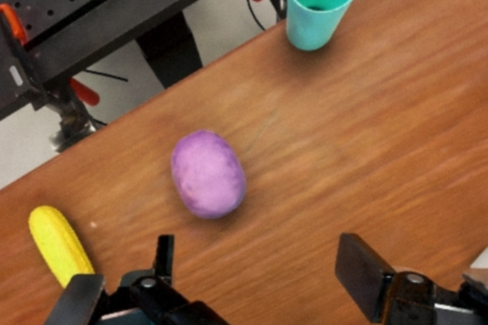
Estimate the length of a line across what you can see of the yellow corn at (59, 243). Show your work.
Actual size ≈ 3.1 cm
Edges: (42, 253), (75, 235)
Size in pixels = √((75 - 42)² + (253 - 235)²) = 38 px
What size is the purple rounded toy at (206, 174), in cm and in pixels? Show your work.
Actual size ≈ 6.6 cm
Edges: (187, 135), (226, 213)
Size in pixels = √((226 - 187)² + (213 - 135)²) = 87 px
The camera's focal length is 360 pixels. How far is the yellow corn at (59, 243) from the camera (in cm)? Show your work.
Distance from the camera = focal length × actual size / size in pixels = 360 × 3.1 / 38 = 29.4 cm
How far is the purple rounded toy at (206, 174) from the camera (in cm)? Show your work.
Distance from the camera = focal length × actual size / size in pixels = 360 × 6.6 / 87 = 27.3 cm
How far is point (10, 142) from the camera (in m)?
1.190
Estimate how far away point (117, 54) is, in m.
1.141
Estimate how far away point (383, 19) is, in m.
0.302
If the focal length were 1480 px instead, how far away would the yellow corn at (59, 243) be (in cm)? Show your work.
Distance from the camera = focal length × actual size / size in pixels = 1480 × 3.1 / 38 = 120.7 cm
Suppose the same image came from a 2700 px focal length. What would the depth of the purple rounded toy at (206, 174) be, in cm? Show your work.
Distance from the camera = focal length × actual size / size in pixels = 2700 × 6.6 / 87 = 204.8 cm
